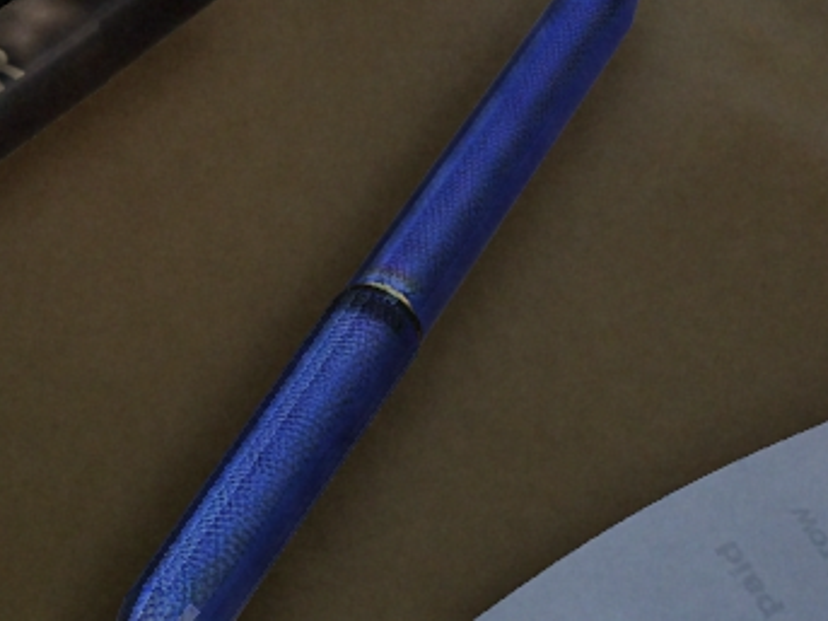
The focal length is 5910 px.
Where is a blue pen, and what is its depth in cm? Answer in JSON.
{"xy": [585, 25], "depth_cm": 74.8}
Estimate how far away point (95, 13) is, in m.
0.725
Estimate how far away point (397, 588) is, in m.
0.697
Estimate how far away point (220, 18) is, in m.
0.751
